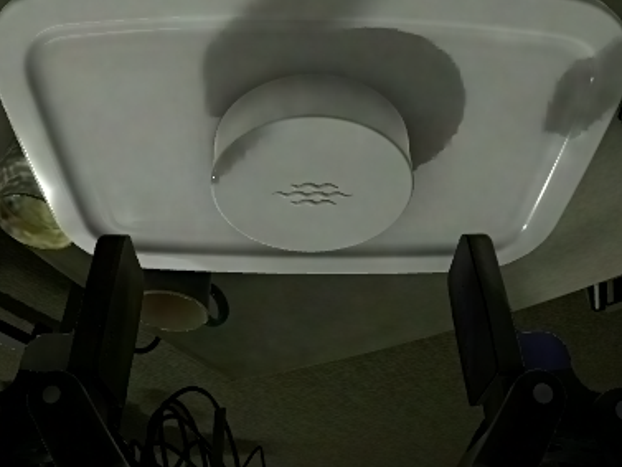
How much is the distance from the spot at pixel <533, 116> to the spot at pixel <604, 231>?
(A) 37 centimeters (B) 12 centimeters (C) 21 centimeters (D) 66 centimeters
A

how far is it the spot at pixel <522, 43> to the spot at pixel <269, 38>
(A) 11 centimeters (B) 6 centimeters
B

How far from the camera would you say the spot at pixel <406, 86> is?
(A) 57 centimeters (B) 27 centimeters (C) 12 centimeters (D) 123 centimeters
C

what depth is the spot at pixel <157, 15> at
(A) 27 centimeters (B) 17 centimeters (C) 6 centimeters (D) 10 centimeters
D

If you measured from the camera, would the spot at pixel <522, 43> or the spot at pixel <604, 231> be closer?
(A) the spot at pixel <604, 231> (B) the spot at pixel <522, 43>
B

